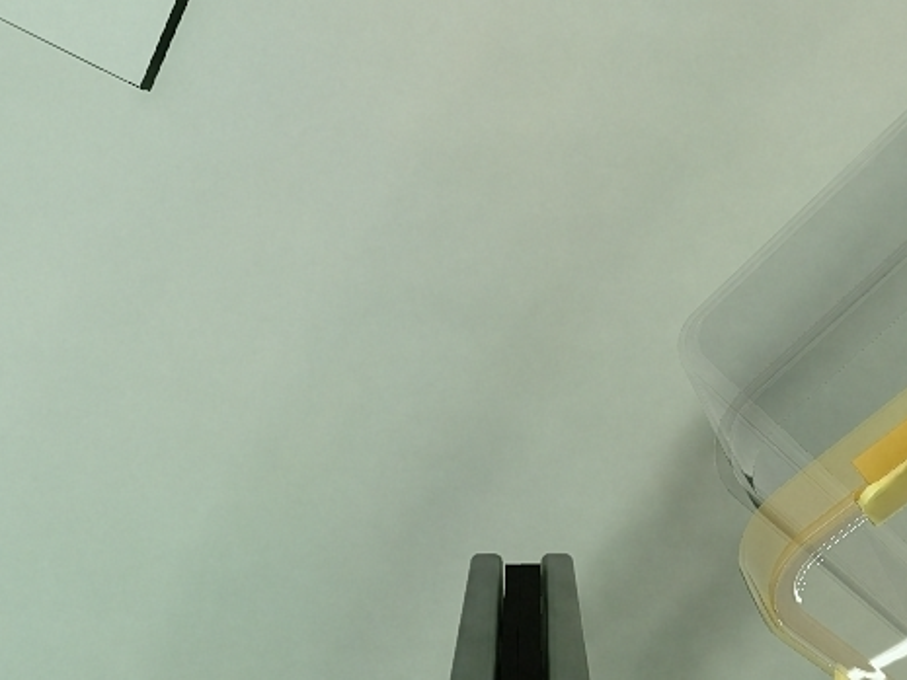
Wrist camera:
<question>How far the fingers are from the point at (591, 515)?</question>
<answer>I'd put it at 17.0 cm.</answer>
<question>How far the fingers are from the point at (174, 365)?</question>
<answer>I'd put it at 16.1 cm.</answer>
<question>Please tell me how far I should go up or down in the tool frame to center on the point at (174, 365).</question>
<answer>It's 2.2 cm down in the gripper's frame.</answer>
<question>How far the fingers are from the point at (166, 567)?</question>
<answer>I'd put it at 19.0 cm.</answer>
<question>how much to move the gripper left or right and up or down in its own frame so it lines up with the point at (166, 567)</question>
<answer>Go 11.1 cm left and 9.1 cm down.</answer>
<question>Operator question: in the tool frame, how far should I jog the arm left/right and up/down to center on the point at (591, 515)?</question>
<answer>Shift 2.1 cm right and 8.7 cm down.</answer>
